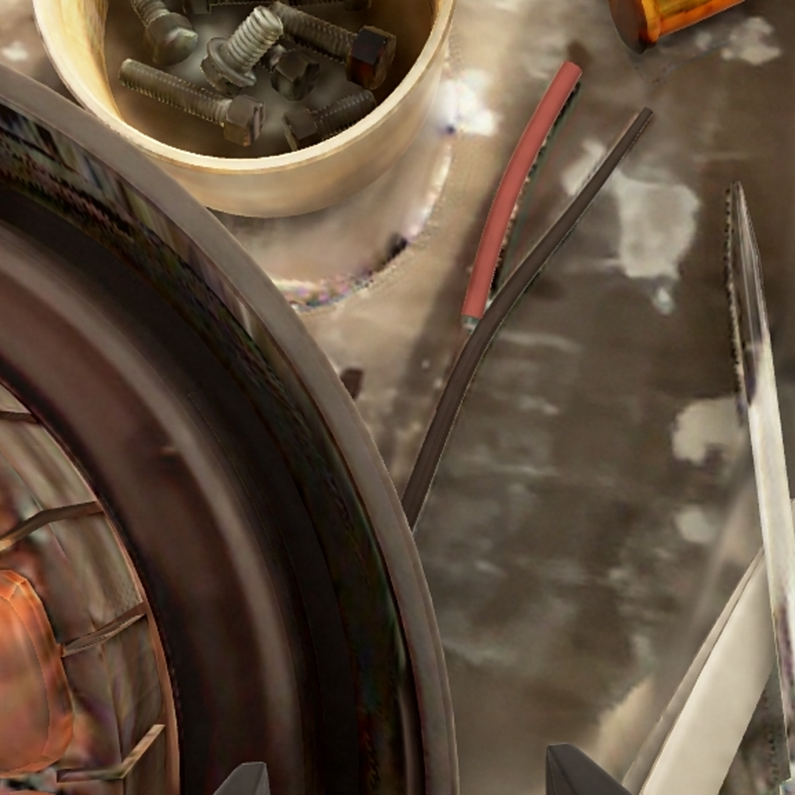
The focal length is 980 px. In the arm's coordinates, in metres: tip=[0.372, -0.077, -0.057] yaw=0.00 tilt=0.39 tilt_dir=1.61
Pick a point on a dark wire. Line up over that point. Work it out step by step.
Dark wire: pixel (425, 471)
Going straight down, the gripper lands at: (407, 780)
Error right in the image ≈ 0.006 m
Error up in the image ≈ 0.035 m
Image right, in the arm's axes = (cos(yaw), sin(yaw)) = (cos(0.00), sin(0.00)) = (1.000, 0.000)
Image up, in the arm's axes = (-sin(yaw), cos(yaw)) = (0.000, 1.000)
Move = error right · image right + error up · image up = 0.006 · (1.000, 0.000) + 0.035 · (0.000, 1.000) = (0.006, 0.035) m
Goal = tip + move = (0.372, -0.077) + (0.006, 0.035) = (0.378, -0.042) m
Length of the move = √(0.006² + 0.035²) = 0.036 m
Lined up before moving (within 0.02 m)? 0.036 ≥ 0.02, so no
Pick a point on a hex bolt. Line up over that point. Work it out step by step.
Hex bolt: pixel (374, 66)
Going straight down, the gripper lands at: (407, 780)
Error right in the image ≈ 0.002 m
Error up in the image ≈ 0.099 m
Image right, in the arm's axes = (cos(yaw), sin(yaw)) = (cos(0.00), sin(0.00)) = (1.000, 0.000)
Image up, in the arm's axes = (-sin(yaw), cos(yaw)) = (0.000, 1.000)
Move = error right · image right + error up · image up = 0.002 · (1.000, 0.000) + 0.099 · (0.000, 1.000) = (0.002, 0.099) m
Goal = tip + move = (0.372, -0.077) + (0.002, 0.099) = (0.374, 0.022) m
Length of the move = √(0.002² + 0.099²) = 0.099 m
Lined up before moving (within 0.02 m)? 0.099 ≥ 0.02, so no
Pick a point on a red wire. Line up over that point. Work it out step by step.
Red wire: pixel (567, 73)
Going straight down, the gripper lands at: (407, 780)
Error right in the image ≈ 0.034 m
Error up in the image ≈ 0.099 m
Image right, in the arm's axes = (cos(yaw), sin(yaw)) = (cos(0.00), sin(0.00)) = (1.000, 0.000)
Image up, in the arm's axes = (-sin(yaw), cos(yaw)) = (0.000, 1.000)
Move = error right · image right + error up · image up = 0.034 · (1.000, 0.000) + 0.099 · (0.000, 1.000) = (0.034, 0.099) m
Goal = tip + move = (0.372, -0.077) + (0.034, 0.099) = (0.406, 0.022) m
Length of the move = √(0.034² + 0.099²) = 0.105 m
Lined up before moving (within 0.02 m)? 0.105 ≥ 0.02, so no
